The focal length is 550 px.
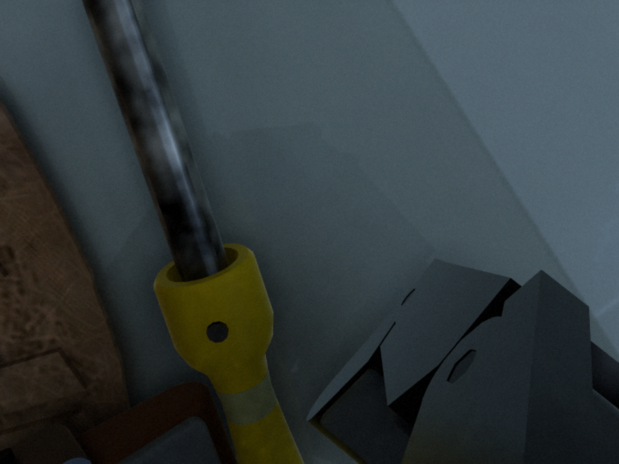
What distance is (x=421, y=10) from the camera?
0.14 meters

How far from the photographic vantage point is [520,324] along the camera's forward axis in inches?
2.20

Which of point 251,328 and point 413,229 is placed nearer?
point 251,328

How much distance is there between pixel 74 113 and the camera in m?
0.13

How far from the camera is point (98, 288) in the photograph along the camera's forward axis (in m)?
0.15

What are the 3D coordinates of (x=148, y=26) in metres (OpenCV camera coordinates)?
(-0.030, -0.038, 0.103)

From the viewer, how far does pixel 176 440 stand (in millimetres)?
125

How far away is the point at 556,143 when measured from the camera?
15.3 centimetres

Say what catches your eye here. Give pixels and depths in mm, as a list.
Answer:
- yellow wood-burning pen (222, 287): 111 mm

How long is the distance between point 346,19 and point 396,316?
0.239 ft

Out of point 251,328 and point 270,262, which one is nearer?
point 251,328

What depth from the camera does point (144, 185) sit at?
140mm

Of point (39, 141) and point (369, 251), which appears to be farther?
point (369, 251)

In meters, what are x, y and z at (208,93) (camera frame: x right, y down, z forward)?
(-0.025, -0.034, 0.136)

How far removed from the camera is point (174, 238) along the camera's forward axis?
0.11 m

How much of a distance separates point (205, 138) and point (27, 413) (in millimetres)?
87

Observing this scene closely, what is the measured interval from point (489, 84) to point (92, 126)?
0.332 feet
